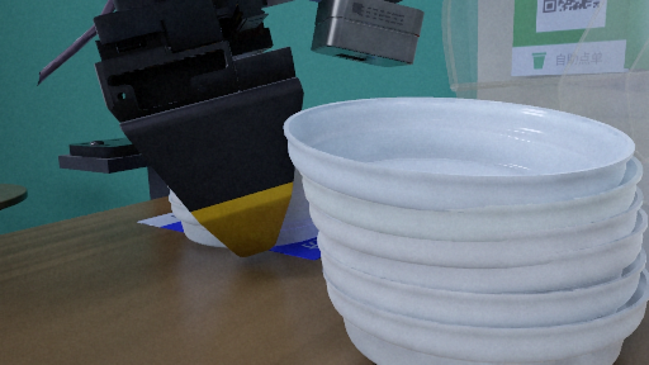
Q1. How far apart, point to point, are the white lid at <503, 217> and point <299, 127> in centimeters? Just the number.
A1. 6.7

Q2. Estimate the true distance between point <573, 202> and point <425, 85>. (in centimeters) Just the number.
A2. 150.7

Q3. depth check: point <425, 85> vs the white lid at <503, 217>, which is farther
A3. point <425, 85>

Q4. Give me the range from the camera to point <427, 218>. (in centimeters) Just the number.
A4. 10.6

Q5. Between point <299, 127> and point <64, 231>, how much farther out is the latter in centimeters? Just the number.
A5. 12.1

